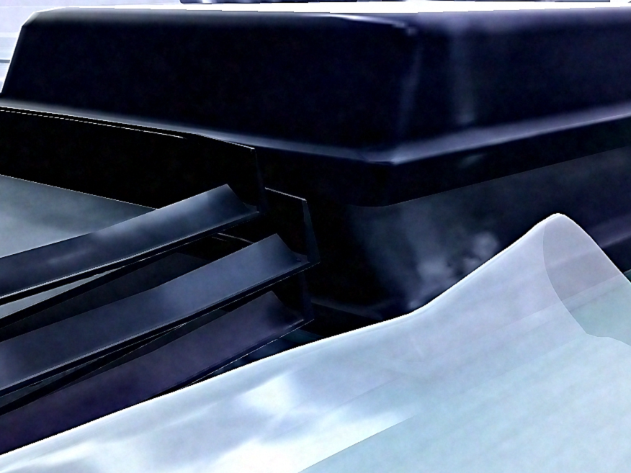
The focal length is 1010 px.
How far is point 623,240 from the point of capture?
60.3 cm

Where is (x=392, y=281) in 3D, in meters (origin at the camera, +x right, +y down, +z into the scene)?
(0.037, 0.021, 0.480)

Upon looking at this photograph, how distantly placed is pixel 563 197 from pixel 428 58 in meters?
0.18

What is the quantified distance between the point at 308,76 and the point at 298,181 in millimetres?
49

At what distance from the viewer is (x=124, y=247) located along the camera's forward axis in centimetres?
38.1

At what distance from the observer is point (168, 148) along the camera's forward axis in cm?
46.6

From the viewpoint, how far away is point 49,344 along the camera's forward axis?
337 millimetres

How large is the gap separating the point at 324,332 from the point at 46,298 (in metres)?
0.17

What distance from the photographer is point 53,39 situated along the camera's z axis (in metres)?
0.60

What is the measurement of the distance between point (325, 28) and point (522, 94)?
120 millimetres

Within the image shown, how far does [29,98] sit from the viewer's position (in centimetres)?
61.5

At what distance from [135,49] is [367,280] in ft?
0.61

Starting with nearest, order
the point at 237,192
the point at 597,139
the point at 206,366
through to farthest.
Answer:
the point at 206,366, the point at 237,192, the point at 597,139

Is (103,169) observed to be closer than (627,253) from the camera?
Yes

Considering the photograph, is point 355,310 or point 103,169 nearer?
point 355,310

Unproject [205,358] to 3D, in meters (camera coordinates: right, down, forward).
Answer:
(-0.044, 0.049, 0.402)

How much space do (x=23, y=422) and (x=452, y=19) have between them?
0.26 metres

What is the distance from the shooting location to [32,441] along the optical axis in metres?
0.34

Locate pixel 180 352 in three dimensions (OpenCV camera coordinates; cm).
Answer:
(-5.3, 4.6, 39.7)

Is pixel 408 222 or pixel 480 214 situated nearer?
pixel 408 222

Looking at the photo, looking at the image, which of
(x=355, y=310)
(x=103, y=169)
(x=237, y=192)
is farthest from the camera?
(x=103, y=169)

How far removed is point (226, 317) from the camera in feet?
1.39

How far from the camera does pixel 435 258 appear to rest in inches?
19.75
